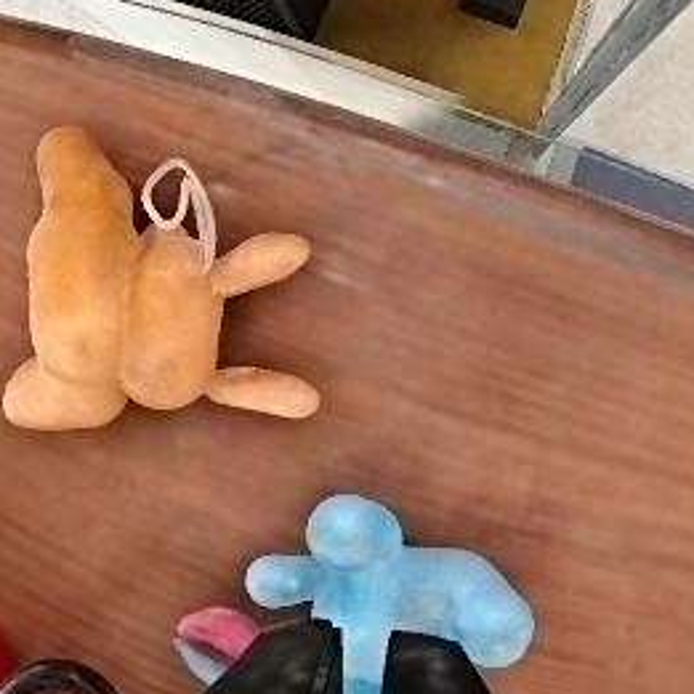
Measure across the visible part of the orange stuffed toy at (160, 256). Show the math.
Actual size ≈ 5.5 cm
Edges: (160, 167), (160, 409)
Size in pixels = 409 - 167 = 242 px
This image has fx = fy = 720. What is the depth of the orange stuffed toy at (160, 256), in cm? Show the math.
Depth = focal length × actual size / size in pixels = 720 × 5.5 / 242 = 16.4 cm
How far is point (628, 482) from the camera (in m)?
0.174
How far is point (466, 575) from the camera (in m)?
0.154
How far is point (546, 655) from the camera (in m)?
0.174
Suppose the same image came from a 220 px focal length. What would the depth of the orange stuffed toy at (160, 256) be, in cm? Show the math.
Depth = focal length × actual size / size in pixels = 220 × 5.5 / 242 = 5.0 cm
